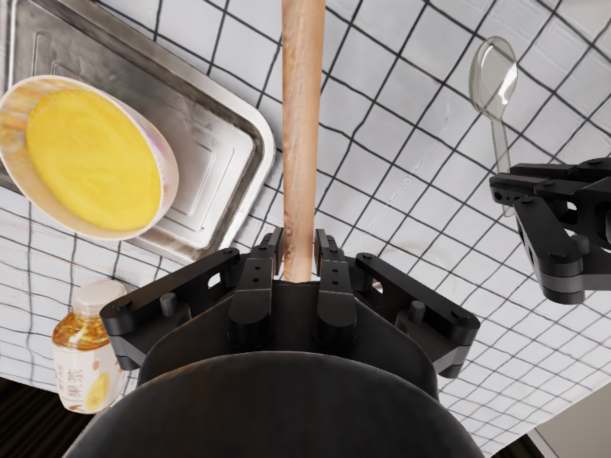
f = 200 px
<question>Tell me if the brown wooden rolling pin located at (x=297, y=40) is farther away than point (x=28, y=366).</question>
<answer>no</answer>
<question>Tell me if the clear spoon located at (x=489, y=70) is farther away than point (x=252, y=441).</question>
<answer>yes</answer>
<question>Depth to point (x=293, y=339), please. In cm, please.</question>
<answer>6.0 centimeters</answer>
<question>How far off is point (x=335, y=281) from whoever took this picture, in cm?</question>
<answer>7.9 centimeters</answer>
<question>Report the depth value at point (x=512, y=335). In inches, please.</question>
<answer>11.3 inches</answer>
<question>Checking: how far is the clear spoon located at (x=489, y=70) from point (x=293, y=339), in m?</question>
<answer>0.205 meters</answer>
